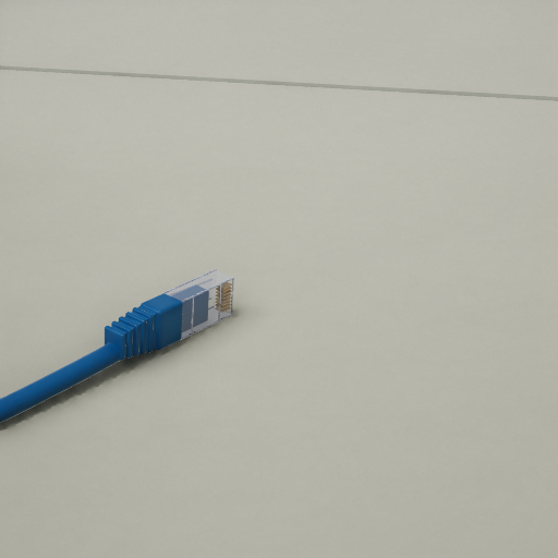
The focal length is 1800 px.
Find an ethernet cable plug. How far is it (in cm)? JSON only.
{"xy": [185, 319], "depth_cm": 48.5}
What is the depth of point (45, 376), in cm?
45.7
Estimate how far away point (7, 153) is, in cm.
59.2
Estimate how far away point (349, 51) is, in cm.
68.4
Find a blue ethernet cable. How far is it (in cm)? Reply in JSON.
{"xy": [87, 370], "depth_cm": 46.2}
